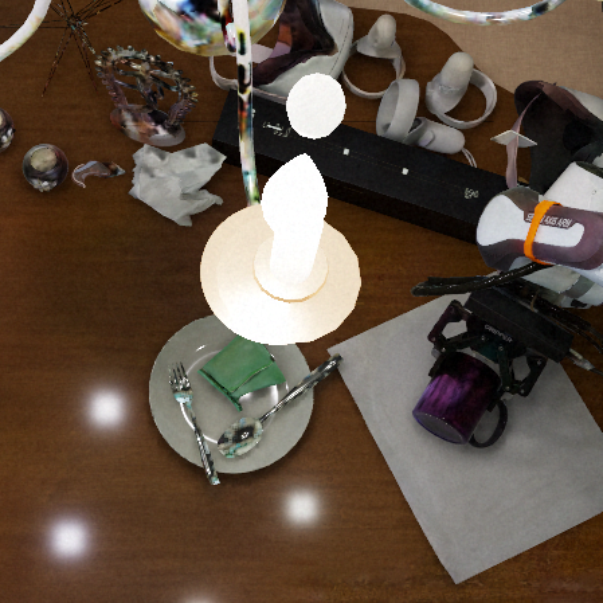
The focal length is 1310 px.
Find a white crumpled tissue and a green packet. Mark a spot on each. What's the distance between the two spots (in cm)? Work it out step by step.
White crumpled tissue: pixel (196, 167), depth ≈ 184.1 cm
Green packet: pixel (241, 363), depth ≈ 175.7 cm
Offset across the image ≈ 27.6 cm
Depth offset = 184.1 - 175.7 = 8.4 cm
Total distance = sqrt(offset across the image^2 + depth offset^2) = sqrt(27.6^2 + 8.4^2) = 28.8 cm
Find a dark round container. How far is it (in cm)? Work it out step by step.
Pixel: (47, 184)
Edges: (28, 150), (61, 183)
Apparent span = sqrt((61 - 28)^2 + (183 - 150)^2) = 47 px
Physical span ≈ 6.4 cm
Distance = focal length * physical span / apparent span = 1310 * 6.4 / 47 = 178.4 cm
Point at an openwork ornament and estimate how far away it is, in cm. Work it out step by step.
Pixel: (143, 118)
Edges: (102, 81), (187, 111)
Apparent span = sqrt((187 - 102)^2 + (111 - 81)^2) = 90 px
Physical span ≈ 12.5 cm
Distance = focal length * physical span / apparent span = 1310 * 12.5 / 90 = 181.9 cm
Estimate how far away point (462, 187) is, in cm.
180.1
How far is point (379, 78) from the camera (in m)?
1.937
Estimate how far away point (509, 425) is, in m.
1.758
